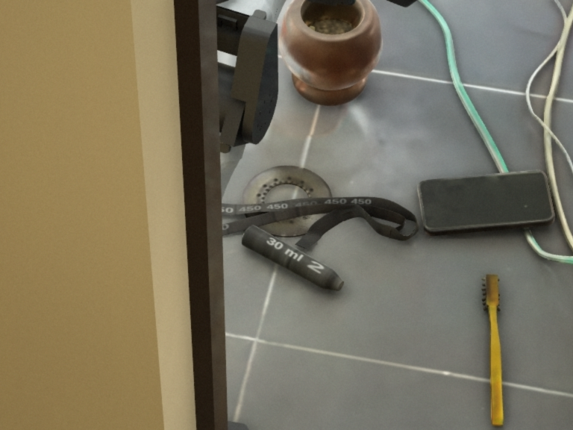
1. Looking at this photo, what's the depth of the flat black slab seen at (468, 214)?
roughly 2.00 metres
2. Checking: how far is the grey strap seen at (277, 205) from my camera right now?
roughly 2.02 metres
3. Find the distance between the flat black slab seen at (468, 214) and the green cord seen at (480, 128).
roughly 0.13 metres
4. Checking: how far is the green cord seen at (480, 128) from my camera right now?
roughly 2.09 metres
5. Measure how far the grey strap seen at (277, 205) and the spot at pixel (242, 231) are from each other.
roughly 0.05 metres
6. Give me the direct distance from the spot at pixel (66, 160) to the brown pot seen at (321, 67).
roughly 1.16 metres
7. What is the depth value of the metal ring disc seen at (256, 184)?
roughly 2.04 metres
